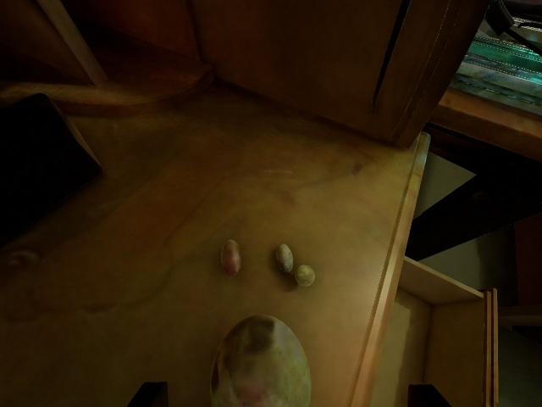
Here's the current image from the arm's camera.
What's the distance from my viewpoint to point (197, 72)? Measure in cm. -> 26.5
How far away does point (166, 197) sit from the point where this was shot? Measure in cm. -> 19.1
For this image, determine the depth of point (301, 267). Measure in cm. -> 14.6
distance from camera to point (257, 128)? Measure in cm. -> 24.1
